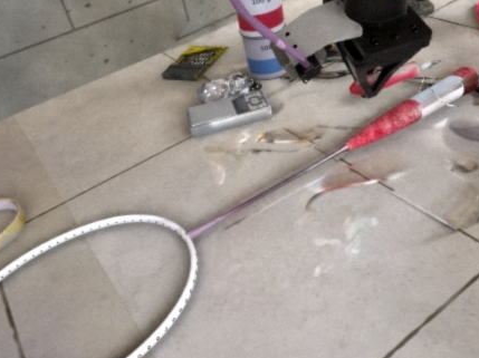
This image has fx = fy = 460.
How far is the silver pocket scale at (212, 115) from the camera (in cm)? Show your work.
Physical span ≈ 11.7 cm
Edges: (188, 123), (269, 102)
Span in pixels = sqrt((269 - 188)^2 + (123 - 102)^2) = 84 px
Distance from the camera = focal length * physical span / span in pixels = 460 * 11.7 / 84 = 64.1 cm
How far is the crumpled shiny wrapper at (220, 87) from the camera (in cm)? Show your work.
Physical span ≈ 9.3 cm
Edges: (197, 94), (256, 79)
Span in pixels = sqrt((256 - 197)^2 + (94 - 79)^2) = 61 px
Distance from the camera = focal length * physical span / span in pixels = 460 * 9.3 / 61 = 70.1 cm
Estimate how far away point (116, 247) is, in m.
0.502
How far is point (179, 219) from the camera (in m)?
0.520
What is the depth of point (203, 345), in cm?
39.2
